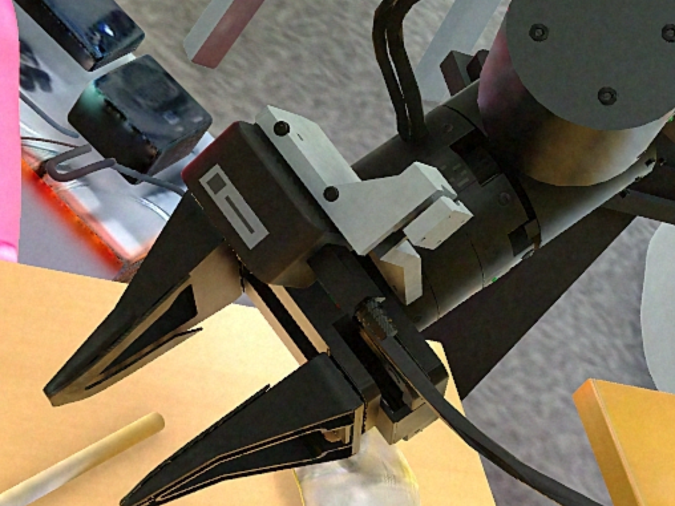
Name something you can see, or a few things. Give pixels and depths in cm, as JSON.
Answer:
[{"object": "black power adapter", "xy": [120, 110], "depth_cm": 130.0}, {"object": "stick", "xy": [81, 465], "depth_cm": 64.3}]

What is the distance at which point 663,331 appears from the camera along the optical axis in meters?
1.82

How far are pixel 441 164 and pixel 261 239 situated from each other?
3.85 inches

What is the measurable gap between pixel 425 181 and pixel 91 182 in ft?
2.63

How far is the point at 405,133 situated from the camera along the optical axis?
61.4 centimetres

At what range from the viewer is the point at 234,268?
2.044 feet

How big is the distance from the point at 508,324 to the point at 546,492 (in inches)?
22.68

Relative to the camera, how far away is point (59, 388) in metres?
0.60

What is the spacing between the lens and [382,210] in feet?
1.73

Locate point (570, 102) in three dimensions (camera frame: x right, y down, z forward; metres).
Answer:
(0.065, -0.042, 0.537)

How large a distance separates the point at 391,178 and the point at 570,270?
569 mm

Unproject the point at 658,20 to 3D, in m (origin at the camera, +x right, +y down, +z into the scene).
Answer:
(0.090, -0.065, 0.545)

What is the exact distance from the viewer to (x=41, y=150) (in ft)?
4.25

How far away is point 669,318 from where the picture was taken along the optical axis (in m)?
1.82

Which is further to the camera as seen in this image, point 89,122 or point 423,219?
point 89,122

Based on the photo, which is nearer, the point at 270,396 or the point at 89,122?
the point at 270,396

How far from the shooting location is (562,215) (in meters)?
0.62

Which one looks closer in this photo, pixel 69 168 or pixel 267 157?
pixel 267 157
